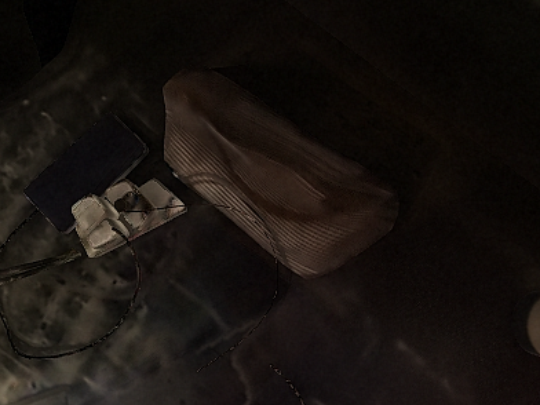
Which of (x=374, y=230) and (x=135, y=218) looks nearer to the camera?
(x=135, y=218)

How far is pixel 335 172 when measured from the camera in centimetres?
36.0

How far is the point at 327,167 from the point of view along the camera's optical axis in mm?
360

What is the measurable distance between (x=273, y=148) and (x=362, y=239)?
16.5cm

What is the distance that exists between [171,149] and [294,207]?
0.162 meters

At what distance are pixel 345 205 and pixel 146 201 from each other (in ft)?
0.623

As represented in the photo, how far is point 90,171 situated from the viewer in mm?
456

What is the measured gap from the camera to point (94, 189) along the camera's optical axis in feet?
1.490

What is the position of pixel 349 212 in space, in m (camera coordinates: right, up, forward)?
(0.075, -0.010, 0.401)

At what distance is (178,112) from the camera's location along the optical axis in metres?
0.406

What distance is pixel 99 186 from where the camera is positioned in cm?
45.5

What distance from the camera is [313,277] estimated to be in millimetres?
478

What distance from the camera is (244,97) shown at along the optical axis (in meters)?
0.352

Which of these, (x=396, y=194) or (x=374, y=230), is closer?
(x=396, y=194)

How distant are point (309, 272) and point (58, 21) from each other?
38.8 centimetres

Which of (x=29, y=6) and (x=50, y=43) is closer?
(x=29, y=6)

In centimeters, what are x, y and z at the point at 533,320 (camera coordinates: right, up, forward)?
(30.2, -13.5, 48.6)
